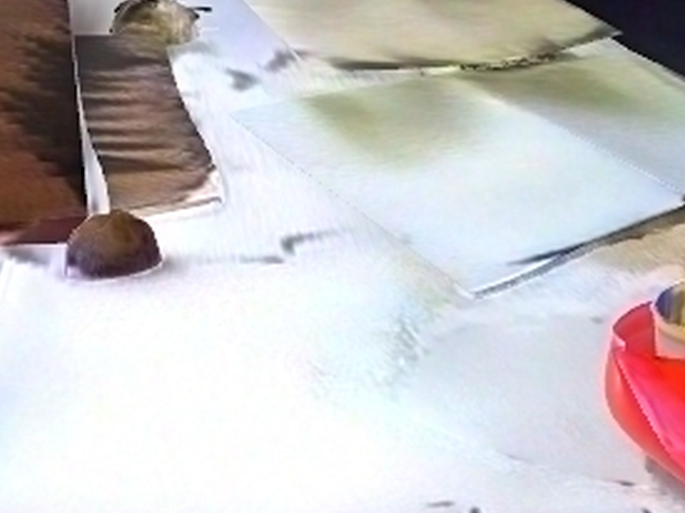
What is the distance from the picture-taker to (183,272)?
1741mm

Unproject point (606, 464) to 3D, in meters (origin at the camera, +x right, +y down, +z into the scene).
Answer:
(0.199, 0.157, 1.185)

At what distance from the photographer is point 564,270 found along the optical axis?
1603mm

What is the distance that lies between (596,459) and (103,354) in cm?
53.7

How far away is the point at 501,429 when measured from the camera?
1.27 metres

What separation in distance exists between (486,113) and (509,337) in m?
0.84

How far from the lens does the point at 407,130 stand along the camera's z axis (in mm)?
2220

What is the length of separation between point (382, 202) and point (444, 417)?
2.033 ft

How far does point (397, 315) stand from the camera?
5.051 ft

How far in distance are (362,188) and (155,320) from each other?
444 mm

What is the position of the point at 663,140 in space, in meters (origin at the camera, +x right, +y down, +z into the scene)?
(0.409, -0.148, 2.005)

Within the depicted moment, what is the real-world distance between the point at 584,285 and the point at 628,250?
106 mm

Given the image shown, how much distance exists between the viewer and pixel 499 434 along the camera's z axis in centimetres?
126.0

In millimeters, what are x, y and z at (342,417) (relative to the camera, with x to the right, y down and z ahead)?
(0, 135, 1332)

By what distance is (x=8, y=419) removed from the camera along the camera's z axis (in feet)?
4.59

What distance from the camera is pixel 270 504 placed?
1.19 m

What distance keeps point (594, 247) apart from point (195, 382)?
468 millimetres

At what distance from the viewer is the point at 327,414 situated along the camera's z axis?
1341 millimetres
